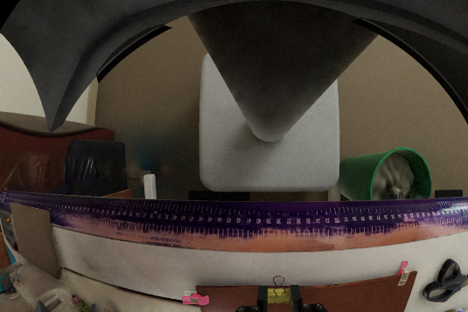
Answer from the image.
> What left-right and up-down translation of the end effector aligns it with the taupe rectangular sheet located at (x=33, y=229), leaving depth alone? Measure in centimeters. Leave out the unit. Count left and up as positive.
(41.6, 0.6)
> What left-right and up-down translation of the end effector aligns it with the large dark grey scissors located at (x=440, y=281), leaving depth alone? Measure in centimeters. Leave out the unit. Count left and up as positive.
(-23.2, -4.7)
> How far past the fingertips, in the pointing direction, is the taupe rectangular sheet located at (x=33, y=229)? Measure in centimeters. Leave out the unit.
3.2
> Along the gripper's pointing direction, how far is the fingertip plane from the large dark grey scissors located at (x=440, y=281)? Measure in centimeters. Leave out the unit.
2.6
